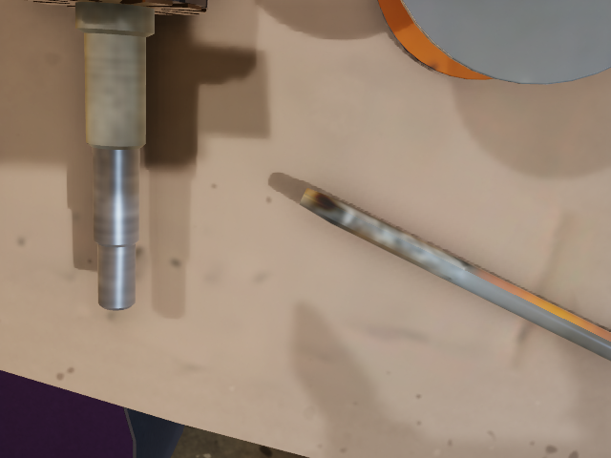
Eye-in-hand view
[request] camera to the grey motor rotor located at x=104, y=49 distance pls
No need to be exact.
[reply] The estimated depth of the grey motor rotor located at x=104, y=49 from the camera is 16 cm.
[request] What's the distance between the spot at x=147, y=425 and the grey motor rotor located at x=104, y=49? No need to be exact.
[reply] In the real scene, the spot at x=147, y=425 and the grey motor rotor located at x=104, y=49 are separated by 57 cm, point to point.
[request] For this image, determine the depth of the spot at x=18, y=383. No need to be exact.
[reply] Relative to the camera, the spot at x=18, y=383 sits at a depth of 63 cm.
